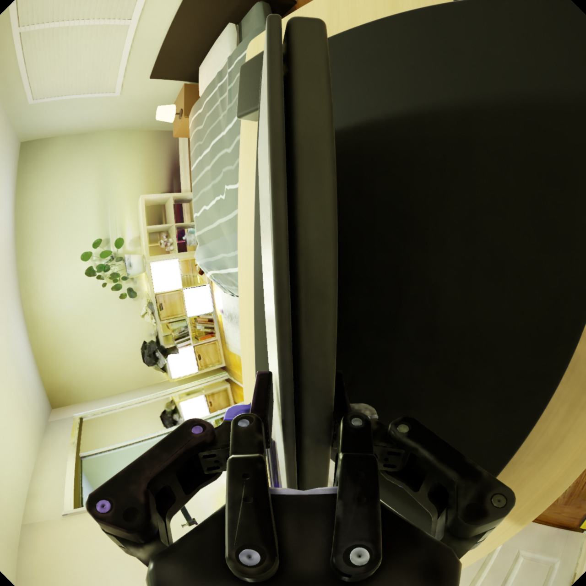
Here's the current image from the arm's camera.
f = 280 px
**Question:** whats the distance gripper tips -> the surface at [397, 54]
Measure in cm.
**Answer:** 24.4

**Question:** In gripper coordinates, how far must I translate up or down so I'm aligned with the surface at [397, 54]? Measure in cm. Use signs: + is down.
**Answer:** -22.3

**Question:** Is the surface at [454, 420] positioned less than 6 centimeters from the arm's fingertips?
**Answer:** nope

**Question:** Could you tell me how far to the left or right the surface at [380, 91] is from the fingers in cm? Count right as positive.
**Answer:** +6.5

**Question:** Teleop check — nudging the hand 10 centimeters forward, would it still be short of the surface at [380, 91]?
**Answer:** nope

